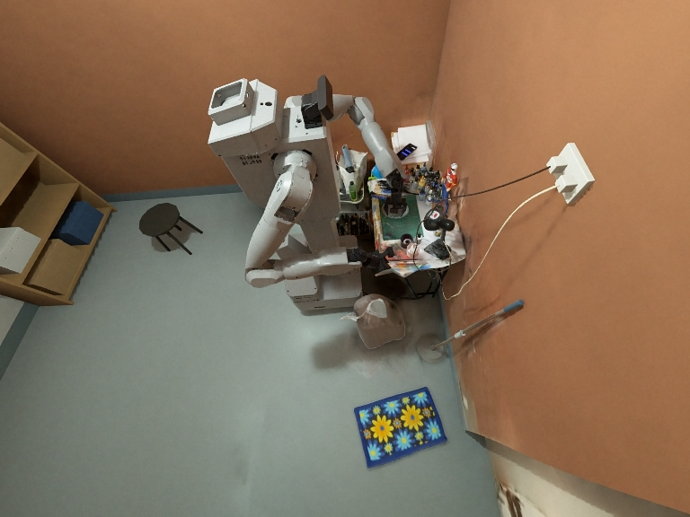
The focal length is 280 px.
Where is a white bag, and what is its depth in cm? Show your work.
Pixel: (358, 162)
Edge pixels: (345, 186), (357, 151)
Size in pixels = sqrt((357 - 345)**2 + (186 - 151)**2) = 37 px
Physical size ~ 30.1 cm
Depth = focal length * physical size / size in pixels = 280 * 30.1 / 37 = 227.8 cm
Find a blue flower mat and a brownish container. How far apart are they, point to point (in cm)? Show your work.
Blue flower mat: pixel (391, 421), depth ~ 172.9 cm
Brownish container: pixel (375, 331), depth ~ 182.0 cm
Difference in the image plane ~ 53.9 cm
Depth difference = 182.0 - 172.9 = 9.1 cm
Straight-line distance = sqrt(difference in the image plane**2 + depth difference**2) = sqrt(53.9**2 + 9.1**2) = 54.7 cm
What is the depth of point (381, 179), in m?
1.725
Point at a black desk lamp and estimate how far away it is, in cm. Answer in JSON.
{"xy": [441, 254], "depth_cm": 139.0}
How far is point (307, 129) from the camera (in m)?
0.957
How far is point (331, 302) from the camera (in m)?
1.955
